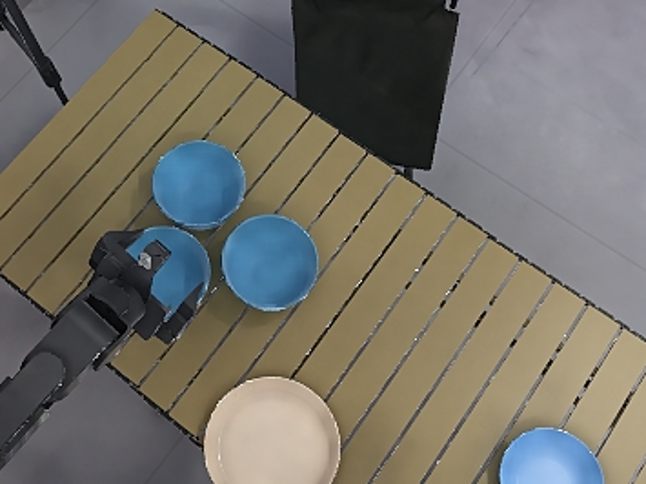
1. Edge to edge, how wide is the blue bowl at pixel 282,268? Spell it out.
Fourteen centimetres.
